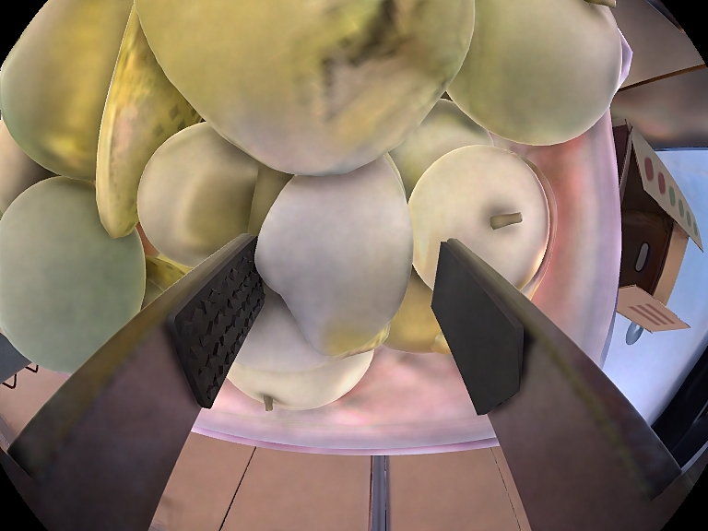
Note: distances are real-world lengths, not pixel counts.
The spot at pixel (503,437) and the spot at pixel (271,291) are 8.4 cm apart.
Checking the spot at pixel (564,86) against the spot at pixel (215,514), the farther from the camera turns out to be the spot at pixel (215,514).
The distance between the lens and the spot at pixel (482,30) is 6.4 cm.
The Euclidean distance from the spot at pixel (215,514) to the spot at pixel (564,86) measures 91.9 cm.
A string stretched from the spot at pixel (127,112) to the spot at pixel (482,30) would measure 12.5 cm.
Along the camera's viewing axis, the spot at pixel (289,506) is 53.3 cm out.
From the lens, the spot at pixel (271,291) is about 9.7 cm away.
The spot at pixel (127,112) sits 6.4 cm from the camera.
